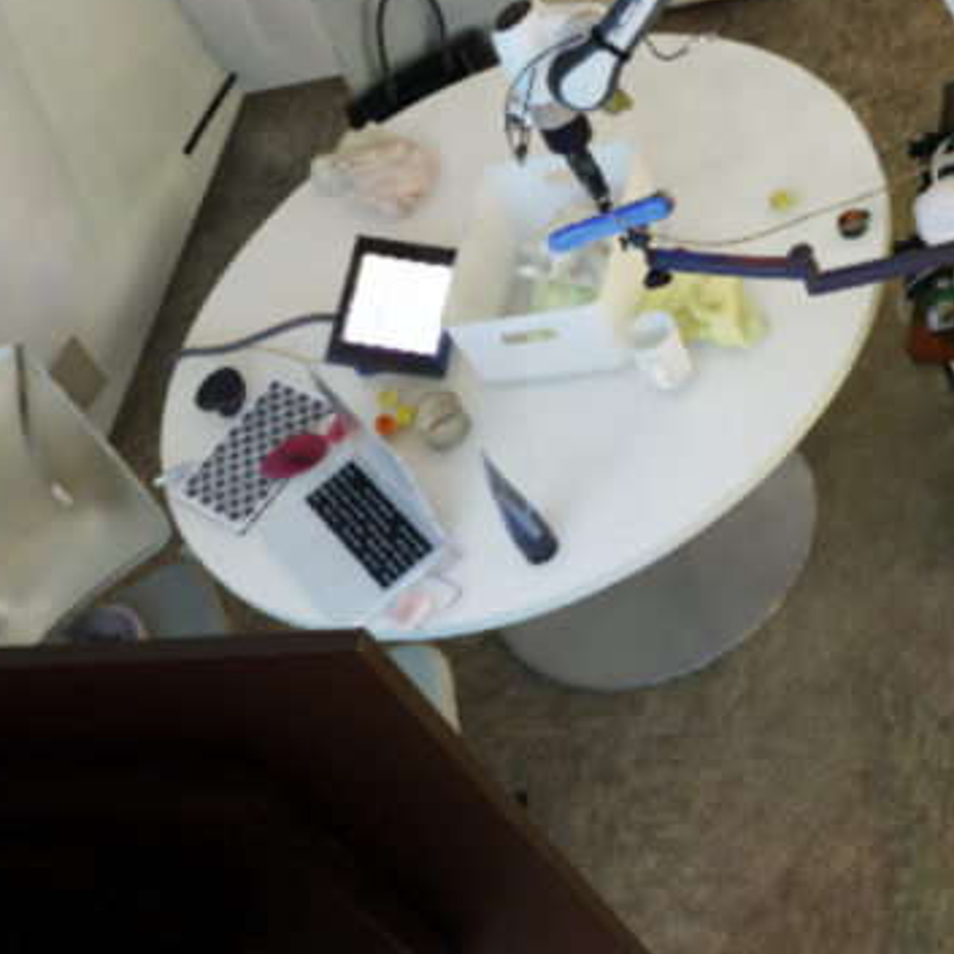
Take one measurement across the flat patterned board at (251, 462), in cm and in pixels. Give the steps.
Physical size ≈ 29.2 cm
Edge pixels: (205, 515), (313, 391)
Apparent size = √((313 - 205)² + (515 - 391)²) = 164 px
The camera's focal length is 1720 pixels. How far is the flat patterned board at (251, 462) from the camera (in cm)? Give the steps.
Distance from the camera = focal length · physical size / apparent size = 1720 · 29.2 / 164 = 306.2 cm
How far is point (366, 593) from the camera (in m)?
2.706
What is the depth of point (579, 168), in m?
2.632
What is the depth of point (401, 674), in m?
1.255
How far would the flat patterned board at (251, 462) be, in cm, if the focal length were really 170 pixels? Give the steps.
Distance from the camera = focal length · physical size / apparent size = 170 · 29.2 / 164 = 30.3 cm
